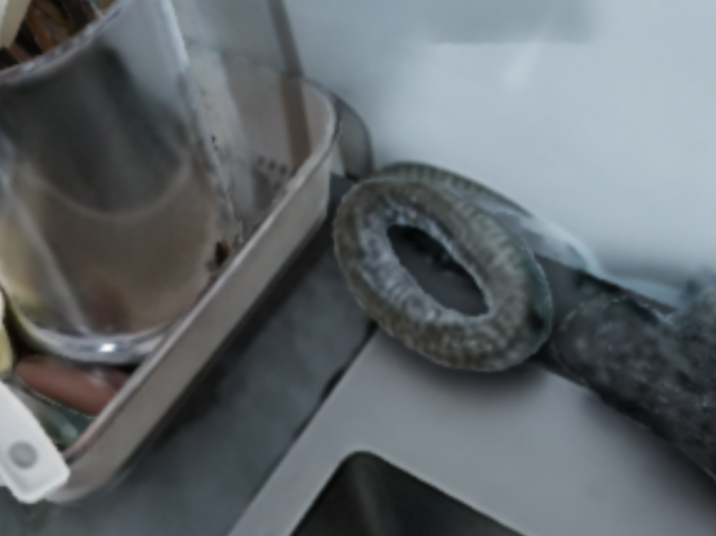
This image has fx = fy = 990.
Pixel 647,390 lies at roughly 0.402 m from the camera.
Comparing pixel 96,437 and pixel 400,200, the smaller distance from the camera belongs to pixel 96,437.
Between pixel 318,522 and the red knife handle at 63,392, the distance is 0.133 m.
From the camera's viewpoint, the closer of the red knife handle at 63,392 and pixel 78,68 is pixel 78,68.
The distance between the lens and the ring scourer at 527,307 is 0.425 m.
